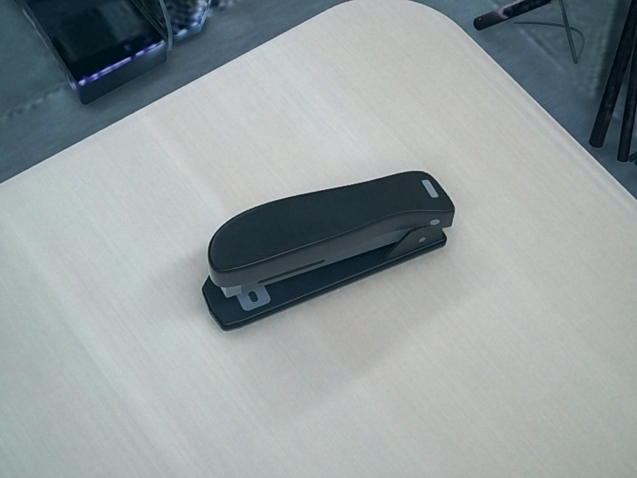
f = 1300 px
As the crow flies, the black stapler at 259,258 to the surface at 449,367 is 10.6 centimeters.
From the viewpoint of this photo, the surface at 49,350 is 59.9 centimeters away.
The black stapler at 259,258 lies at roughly 56.6 centimeters from the camera.
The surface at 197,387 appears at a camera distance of 59.2 centimeters.
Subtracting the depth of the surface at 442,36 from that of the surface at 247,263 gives -14.6 centimeters.
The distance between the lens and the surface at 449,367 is 60.1 centimeters.
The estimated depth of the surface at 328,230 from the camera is 58.5 centimeters.
